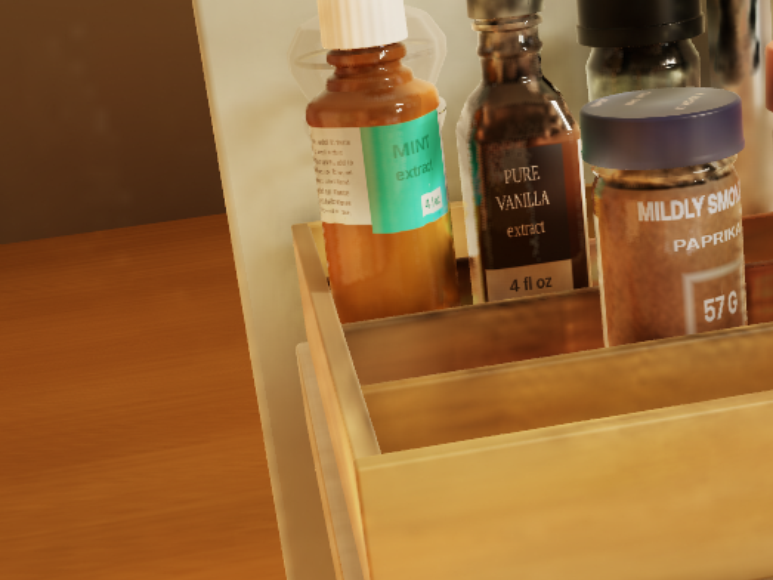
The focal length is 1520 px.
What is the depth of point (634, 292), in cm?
46.0
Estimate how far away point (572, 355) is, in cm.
45.1
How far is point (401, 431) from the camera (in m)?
0.447
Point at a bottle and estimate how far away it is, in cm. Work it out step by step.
Location: (389, 244)
Opposite edges: (313, 157), (441, 138)
Size in the image = √((441 - 313)² + (157 - 138)²) = 129 px
Actual size ≈ 4.4 cm
Distance from the camera = focal length · actual size / size in the image = 1520 · 4.4 / 129 = 51.8 cm
